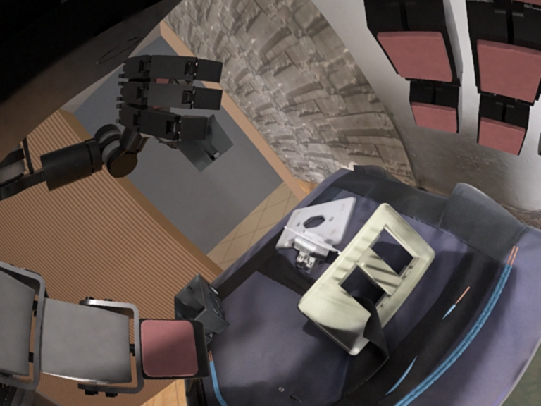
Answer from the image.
Between the spot at 453,236 and the white socket module at 315,245, the one lying at greater depth is the white socket module at 315,245.
From the viewpoint of this photo, the spot at 410,309 is 17.8 cm away.
How much farther the black outlet box at 220,141 is than the cream switch plate at 340,319 from the camera: 12.2 cm.
Judging by eye, the spot at 189,285 is 37.4 cm from the camera.
